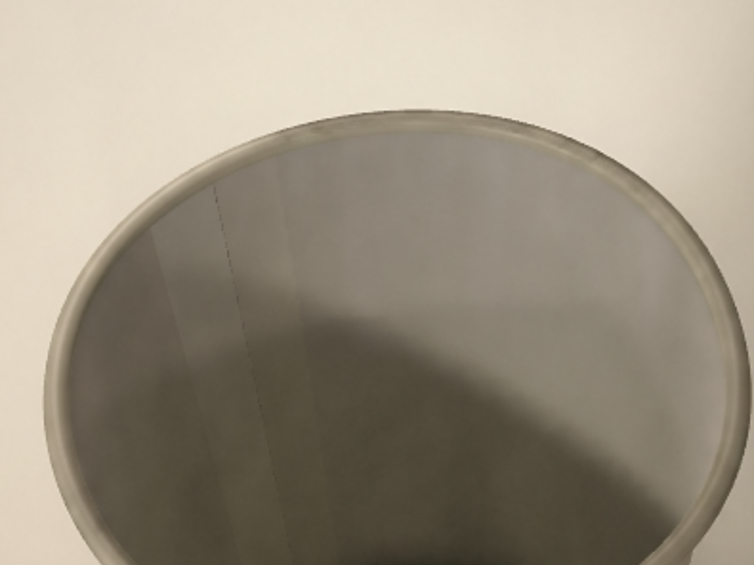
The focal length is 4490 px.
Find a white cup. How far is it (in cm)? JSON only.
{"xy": [460, 439], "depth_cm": 56.4}
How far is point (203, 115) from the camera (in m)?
0.638
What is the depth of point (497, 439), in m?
0.562
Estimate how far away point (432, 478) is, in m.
0.570
